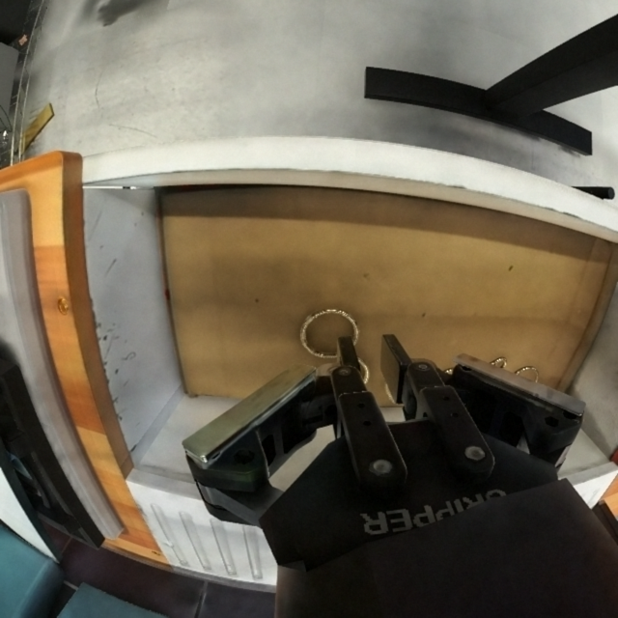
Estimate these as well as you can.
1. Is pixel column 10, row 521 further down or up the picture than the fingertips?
down
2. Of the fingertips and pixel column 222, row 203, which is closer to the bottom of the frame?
the fingertips
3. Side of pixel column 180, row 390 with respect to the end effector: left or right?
left
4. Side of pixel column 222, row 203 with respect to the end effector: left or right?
left
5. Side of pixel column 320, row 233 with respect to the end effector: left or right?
left
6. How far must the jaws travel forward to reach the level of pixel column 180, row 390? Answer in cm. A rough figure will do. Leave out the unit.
3
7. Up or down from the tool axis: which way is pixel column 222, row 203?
up
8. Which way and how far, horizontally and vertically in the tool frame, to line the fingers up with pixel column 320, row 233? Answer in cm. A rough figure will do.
left 3 / up 6
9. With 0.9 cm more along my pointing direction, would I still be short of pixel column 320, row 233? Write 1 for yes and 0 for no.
1
